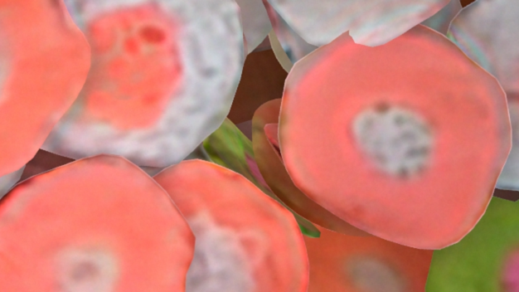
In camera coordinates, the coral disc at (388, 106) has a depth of 54 cm.
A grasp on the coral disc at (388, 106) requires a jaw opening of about 7 cm.
